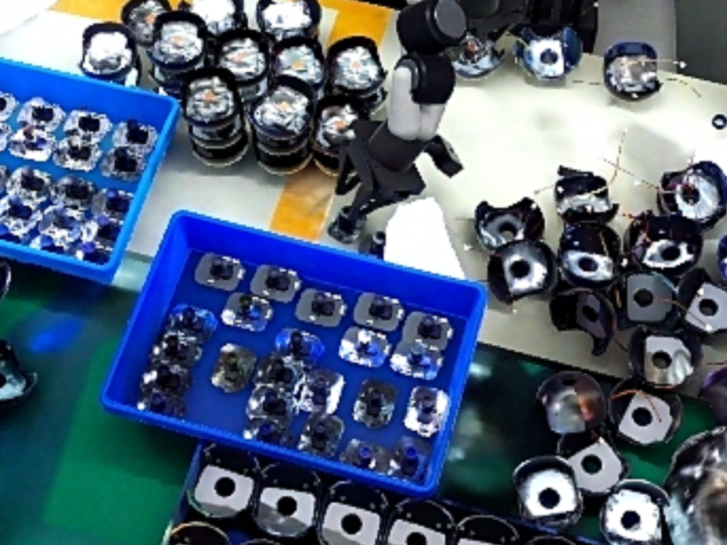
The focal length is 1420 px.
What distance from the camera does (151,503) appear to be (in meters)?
1.622

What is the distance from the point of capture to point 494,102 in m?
1.851

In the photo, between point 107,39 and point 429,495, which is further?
point 107,39

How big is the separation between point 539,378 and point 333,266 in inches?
10.93

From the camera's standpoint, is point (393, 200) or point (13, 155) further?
point (13, 155)

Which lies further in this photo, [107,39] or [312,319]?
[107,39]

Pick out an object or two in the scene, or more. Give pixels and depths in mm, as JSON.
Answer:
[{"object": "housing", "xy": [683, 348], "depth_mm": 1662}]

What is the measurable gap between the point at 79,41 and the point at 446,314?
2.080 ft

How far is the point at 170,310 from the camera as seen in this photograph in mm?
1710

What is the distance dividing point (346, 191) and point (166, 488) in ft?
1.350

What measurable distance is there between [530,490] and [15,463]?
589 millimetres

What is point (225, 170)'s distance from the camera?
1805 mm

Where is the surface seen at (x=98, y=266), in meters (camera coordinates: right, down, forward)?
(-0.309, -0.008, 1.662)

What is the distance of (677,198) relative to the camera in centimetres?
173.5

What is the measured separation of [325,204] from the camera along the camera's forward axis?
70.07 inches

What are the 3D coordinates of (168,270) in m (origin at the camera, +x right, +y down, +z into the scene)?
(-0.233, -0.003, 1.698)

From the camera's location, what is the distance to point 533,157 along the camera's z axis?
181.1cm

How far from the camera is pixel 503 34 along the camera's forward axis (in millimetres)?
1903
